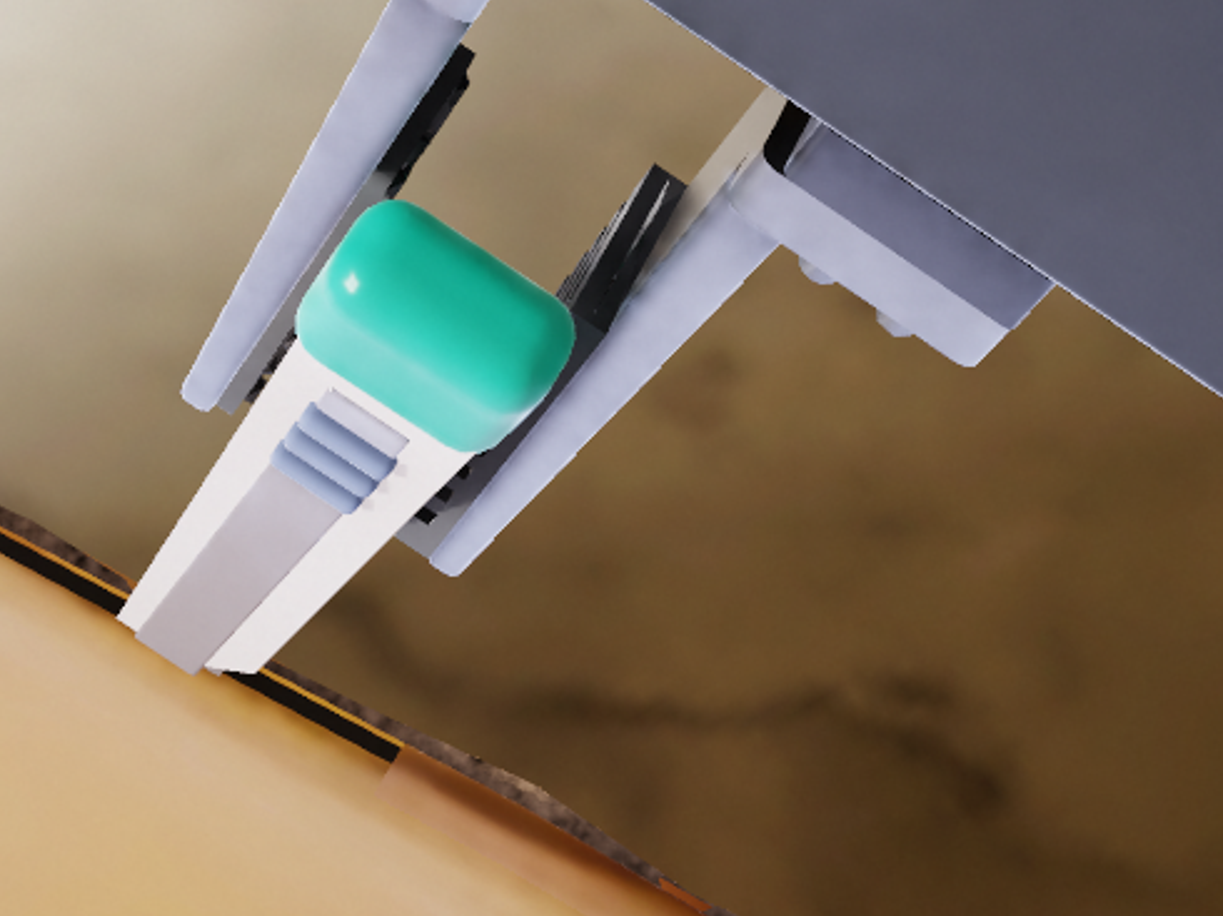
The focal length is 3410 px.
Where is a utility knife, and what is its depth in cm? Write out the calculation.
Position in the image: (363, 475)
Opposite edges: (204, 480), (351, 576)
Span in pixels = √((351 − 204)² + (576 − 480)²) = 176 px
Physical span ≈ 1.8 cm
Distance from the camera = focal length × physical span / span in pixels = 3410 × 1.8 / 176 = 34.9 cm
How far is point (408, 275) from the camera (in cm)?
29.0
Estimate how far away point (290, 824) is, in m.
0.42
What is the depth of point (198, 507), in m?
0.36
